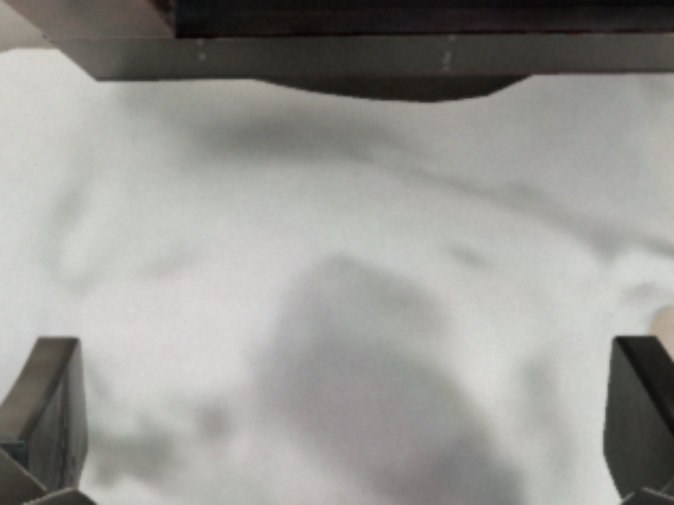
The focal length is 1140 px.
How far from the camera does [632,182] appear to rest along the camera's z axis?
9.03 inches

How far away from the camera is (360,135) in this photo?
0.775ft

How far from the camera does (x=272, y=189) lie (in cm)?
21.4

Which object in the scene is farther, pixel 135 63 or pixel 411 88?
pixel 411 88

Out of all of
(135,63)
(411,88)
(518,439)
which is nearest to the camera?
(518,439)

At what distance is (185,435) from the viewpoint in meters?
0.204

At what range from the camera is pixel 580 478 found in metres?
0.202

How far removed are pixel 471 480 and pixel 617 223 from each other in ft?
0.199

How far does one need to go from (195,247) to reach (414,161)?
0.166ft

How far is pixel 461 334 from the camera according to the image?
0.198 meters

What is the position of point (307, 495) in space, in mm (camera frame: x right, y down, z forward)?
(-5, 43, 200)

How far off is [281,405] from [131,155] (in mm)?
62

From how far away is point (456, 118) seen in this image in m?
0.248

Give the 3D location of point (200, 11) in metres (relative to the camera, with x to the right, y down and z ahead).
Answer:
(-0.024, -0.042, 0.197)

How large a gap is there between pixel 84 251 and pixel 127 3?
0.187 feet

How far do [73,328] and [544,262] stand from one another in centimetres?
8.8

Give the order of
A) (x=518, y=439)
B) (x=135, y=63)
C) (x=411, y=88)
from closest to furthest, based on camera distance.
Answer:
1. (x=518, y=439)
2. (x=135, y=63)
3. (x=411, y=88)

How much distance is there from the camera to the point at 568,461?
200mm

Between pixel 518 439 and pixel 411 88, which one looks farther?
pixel 411 88

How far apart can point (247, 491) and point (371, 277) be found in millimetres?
44

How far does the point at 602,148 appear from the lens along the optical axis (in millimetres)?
236

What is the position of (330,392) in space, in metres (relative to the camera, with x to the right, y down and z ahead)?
(-0.001, 0.024, 0.196)

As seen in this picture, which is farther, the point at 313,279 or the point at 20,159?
the point at 20,159
